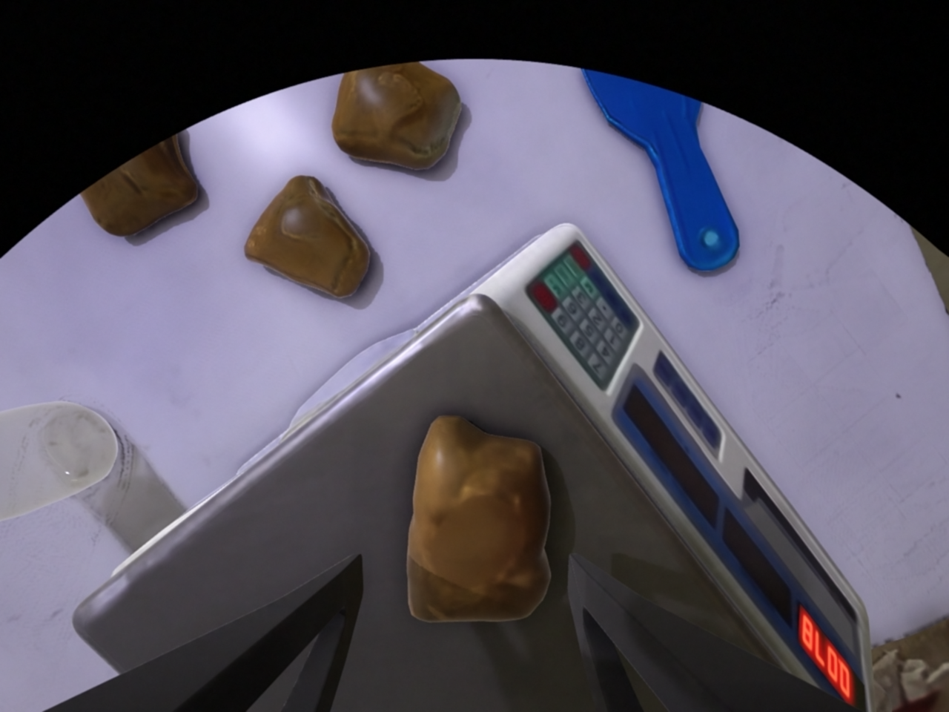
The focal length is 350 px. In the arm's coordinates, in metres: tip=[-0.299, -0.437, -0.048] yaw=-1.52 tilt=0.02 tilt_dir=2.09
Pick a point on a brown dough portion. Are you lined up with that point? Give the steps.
Brown dough portion: pixel (460, 567)
Spot straight below the gripper: (466, 559)
Gap right in the image ≈ -0.002 m
Gap up in the image ≈ -0.003 m
Image right, in the arm's axes = (cos(yaw), sin(yaw)) = (cos(-1.52), sin(-1.52)) = (0.051, -0.999)
Image up, in the arm's axes = (-sin(yaw), cos(yaw)) = (0.999, 0.051)
Move = gap right × image right + gap up × image up = -0.002 × (0.051, -0.999) + (-0.003) × (0.999, 0.051) = (-0.003, 0.002) m
Goal = tip + move = (-0.299, -0.437) + (-0.003, 0.002) = (-0.302, -0.435) m
Distance to move = √((-0.003)² + 0.002²) = 0.004 m
Lined up (within 0.02 m)? 0.004 < 0.02, so yes
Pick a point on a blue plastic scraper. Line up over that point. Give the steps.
Blue plastic scraper: pixel (669, 116)
Spot straight below the gripper: (466, 559)
Gap right in the image ≈ 0.125 m
Gap up in the image ≈ 0.208 m
Image right, in the arm's axes = (cos(yaw), sin(yaw)) = (cos(-1.52), sin(-1.52)) = (0.051, -0.999)
Image up, in the arm's axes = (-sin(yaw), cos(yaw)) = (0.999, 0.051)
Move = gap right × image right + gap up × image up = 0.125 × (0.051, -0.999) + 0.208 × (0.999, 0.051) = (0.214, -0.114) m
Goal = tip + move = (-0.299, -0.437) + (0.214, -0.114) = (-0.085, -0.551) m
Distance to move = √(0.214² + (-0.114)²) = 0.242 m
Lined up already (within 0.02 m)? 0.242 ≥ 0.02, so no
